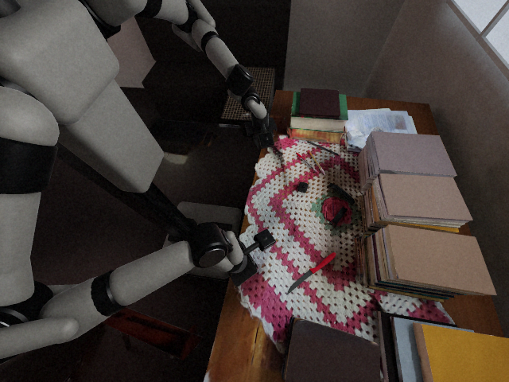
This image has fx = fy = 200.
| lens-to-pale blue book located at (x=400, y=334) distance (centimeters) | 52 |
| width of the paperback located at (x=446, y=263) (centimeters) | 14 |
| camera proximity the crocheted tablecloth located at (x=266, y=294) vs the paperback located at (x=446, y=263) | paperback |
